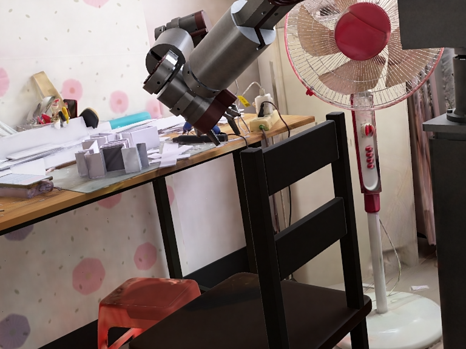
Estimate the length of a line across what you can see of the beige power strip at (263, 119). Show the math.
Actual size: about 5.3 cm
Edges: (257, 115), (273, 125)
Apparent size = sqrt((273 - 257)^2 + (125 - 115)^2) = 19 px
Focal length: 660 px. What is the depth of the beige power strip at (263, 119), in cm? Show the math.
Distance from the camera = focal length * actual size / apparent size = 660 * 5.3 / 19 = 184.1 cm
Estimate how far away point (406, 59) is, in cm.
180.3
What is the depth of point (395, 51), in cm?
180.3
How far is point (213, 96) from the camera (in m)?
1.080
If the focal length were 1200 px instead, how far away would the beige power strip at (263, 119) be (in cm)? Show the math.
Distance from the camera = focal length * actual size / apparent size = 1200 * 5.3 / 19 = 334.7 cm
